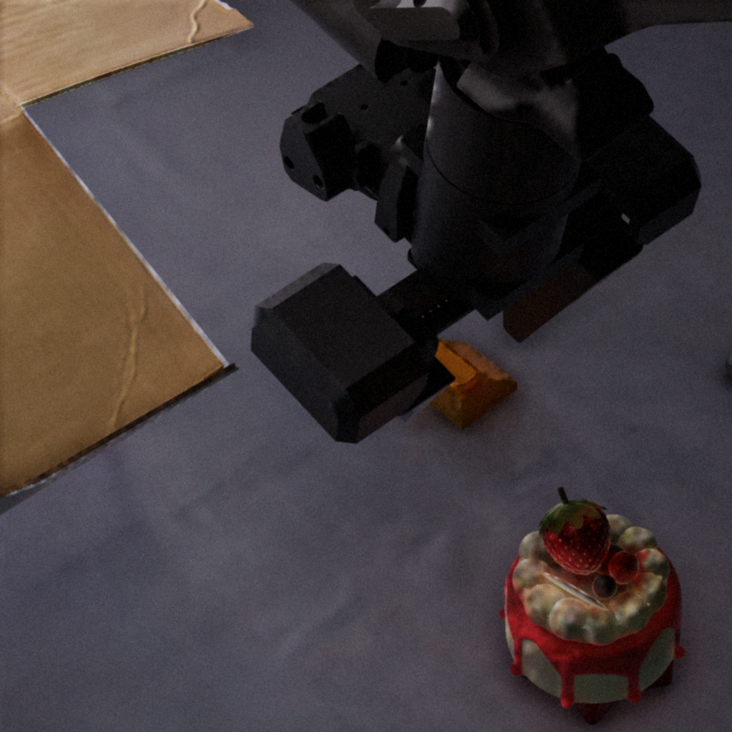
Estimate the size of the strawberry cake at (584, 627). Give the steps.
Physical size ≈ 7.0 cm
Edges: (544, 690), (647, 529)
Size in the image = sqrt((647 - 544)^2 + (690 - 529)^2) = 191 px
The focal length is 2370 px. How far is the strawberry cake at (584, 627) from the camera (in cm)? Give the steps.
Distance from the camera = focal length * physical size / size in the image = 2370 * 7.0 / 191 = 86.9 cm
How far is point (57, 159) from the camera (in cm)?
85.8
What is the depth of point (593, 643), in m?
0.841
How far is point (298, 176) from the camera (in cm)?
90.3
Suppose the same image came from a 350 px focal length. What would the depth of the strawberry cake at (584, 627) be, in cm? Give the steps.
Distance from the camera = focal length * physical size / size in the image = 350 * 7.0 / 191 = 12.8 cm
